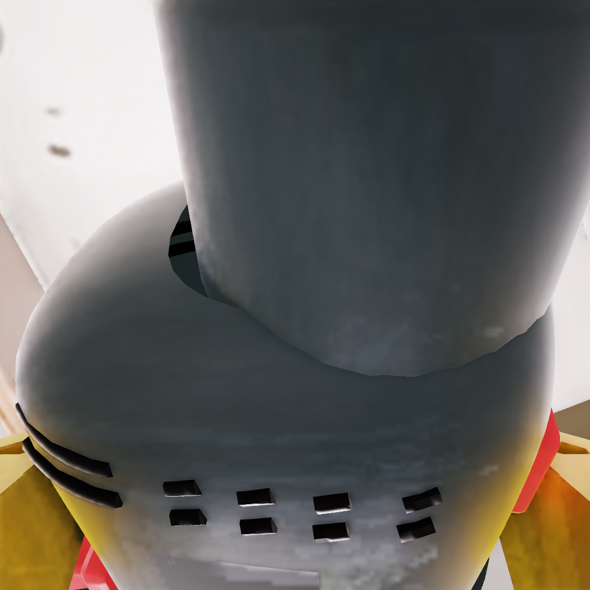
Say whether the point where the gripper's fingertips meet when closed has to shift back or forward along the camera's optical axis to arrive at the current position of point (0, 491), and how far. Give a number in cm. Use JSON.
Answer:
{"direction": "back", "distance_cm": 2.8}

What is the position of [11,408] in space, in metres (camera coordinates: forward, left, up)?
(0.171, 0.095, -0.038)

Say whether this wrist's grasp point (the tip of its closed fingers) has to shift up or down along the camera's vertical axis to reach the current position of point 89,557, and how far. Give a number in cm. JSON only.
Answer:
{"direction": "down", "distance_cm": 3.0}

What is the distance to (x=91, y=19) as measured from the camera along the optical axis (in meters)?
0.18

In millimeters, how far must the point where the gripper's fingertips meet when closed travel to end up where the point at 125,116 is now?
149

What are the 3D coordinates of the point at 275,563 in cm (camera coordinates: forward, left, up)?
(6.2, 0.2, -3.3)

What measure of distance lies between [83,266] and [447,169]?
47 millimetres

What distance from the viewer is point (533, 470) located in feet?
0.22

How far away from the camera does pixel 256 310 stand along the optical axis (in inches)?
1.91

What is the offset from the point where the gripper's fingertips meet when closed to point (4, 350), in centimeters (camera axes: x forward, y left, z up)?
(7.6, 9.6, 0.9)

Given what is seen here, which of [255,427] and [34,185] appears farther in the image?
[34,185]

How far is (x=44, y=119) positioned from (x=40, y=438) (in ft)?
0.56

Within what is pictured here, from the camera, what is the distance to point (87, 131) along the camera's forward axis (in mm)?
193

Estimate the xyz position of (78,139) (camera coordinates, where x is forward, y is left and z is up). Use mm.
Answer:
(194, 82, 59)

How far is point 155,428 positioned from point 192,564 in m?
0.03

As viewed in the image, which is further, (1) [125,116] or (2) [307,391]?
(1) [125,116]

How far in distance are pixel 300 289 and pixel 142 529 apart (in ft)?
0.13

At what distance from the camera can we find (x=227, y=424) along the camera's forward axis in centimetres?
5.0

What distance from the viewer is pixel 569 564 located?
0.07m

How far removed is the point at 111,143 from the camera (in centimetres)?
19.4

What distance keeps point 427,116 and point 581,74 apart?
0.01m

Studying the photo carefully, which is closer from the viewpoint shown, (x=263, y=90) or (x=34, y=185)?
(x=263, y=90)

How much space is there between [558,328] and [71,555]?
0.20m

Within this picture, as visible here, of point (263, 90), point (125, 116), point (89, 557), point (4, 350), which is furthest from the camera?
point (125, 116)

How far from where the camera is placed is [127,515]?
0.199 ft

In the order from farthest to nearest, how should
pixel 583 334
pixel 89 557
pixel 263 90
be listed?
1. pixel 583 334
2. pixel 89 557
3. pixel 263 90

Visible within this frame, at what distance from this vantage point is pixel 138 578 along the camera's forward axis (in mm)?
75
